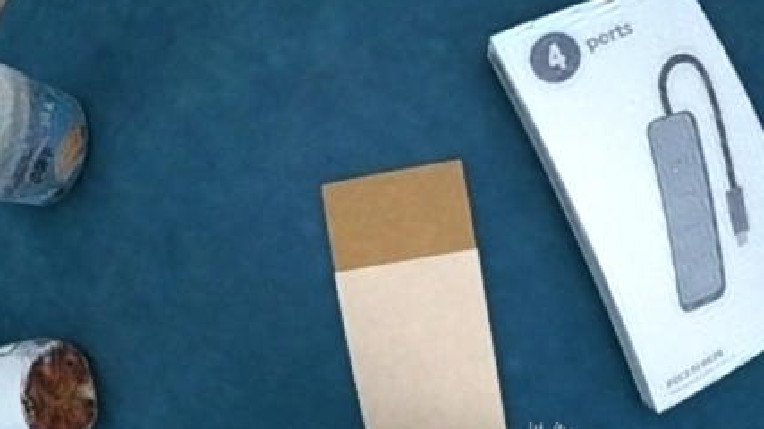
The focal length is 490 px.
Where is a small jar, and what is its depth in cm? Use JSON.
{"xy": [54, 109], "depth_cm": 19.2}
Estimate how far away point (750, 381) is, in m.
0.229
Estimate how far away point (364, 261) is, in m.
0.226
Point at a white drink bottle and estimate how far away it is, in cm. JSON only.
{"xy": [36, 397], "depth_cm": 17.9}
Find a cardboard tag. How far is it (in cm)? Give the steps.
Pixel: (432, 401)
Endpoints: (356, 388), (493, 354)
Size in pixels = sqrt((493 - 356)^2 + (388 - 354)^2) = 141 px
Real size: about 6.8 cm
Distance from the camera = focal length * real size / size in pixels = 490 * 6.8 / 141 = 23.6 cm
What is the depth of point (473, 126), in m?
0.225
